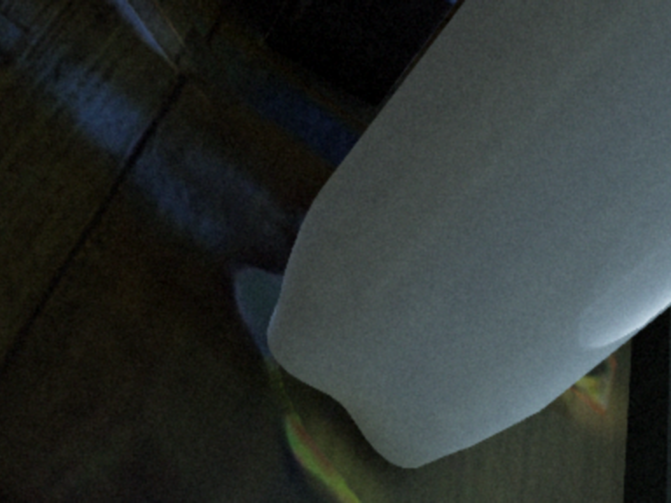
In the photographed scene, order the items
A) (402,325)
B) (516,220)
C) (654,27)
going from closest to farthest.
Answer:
1. (654,27)
2. (516,220)
3. (402,325)

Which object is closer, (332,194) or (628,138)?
(628,138)

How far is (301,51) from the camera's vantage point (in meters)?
0.40

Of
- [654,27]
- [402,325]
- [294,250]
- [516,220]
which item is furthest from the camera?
[294,250]

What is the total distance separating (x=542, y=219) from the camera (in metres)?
0.24

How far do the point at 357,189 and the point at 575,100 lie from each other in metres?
0.07

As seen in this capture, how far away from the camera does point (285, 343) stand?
12.12 inches

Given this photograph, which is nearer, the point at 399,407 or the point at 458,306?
the point at 458,306

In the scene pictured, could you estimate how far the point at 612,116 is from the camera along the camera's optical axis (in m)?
0.23

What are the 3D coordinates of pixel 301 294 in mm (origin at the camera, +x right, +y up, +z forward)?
(-9, -11, 301)

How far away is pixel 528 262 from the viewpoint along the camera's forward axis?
0.25 metres

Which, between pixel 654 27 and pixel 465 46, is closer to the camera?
pixel 654 27

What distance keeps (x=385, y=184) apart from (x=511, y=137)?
41mm

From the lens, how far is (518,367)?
276mm

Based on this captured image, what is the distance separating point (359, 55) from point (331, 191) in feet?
0.35

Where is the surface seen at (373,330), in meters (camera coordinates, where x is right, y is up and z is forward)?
(0.009, -0.019, 0.283)

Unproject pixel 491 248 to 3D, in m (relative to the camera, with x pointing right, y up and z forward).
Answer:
(0.034, 0.001, 0.254)

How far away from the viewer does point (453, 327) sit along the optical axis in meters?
0.27

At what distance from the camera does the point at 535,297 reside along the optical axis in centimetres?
25.8

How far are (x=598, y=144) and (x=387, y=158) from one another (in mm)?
59

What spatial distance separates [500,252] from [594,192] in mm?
27

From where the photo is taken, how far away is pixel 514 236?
0.818ft

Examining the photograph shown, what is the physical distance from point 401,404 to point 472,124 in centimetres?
8.0
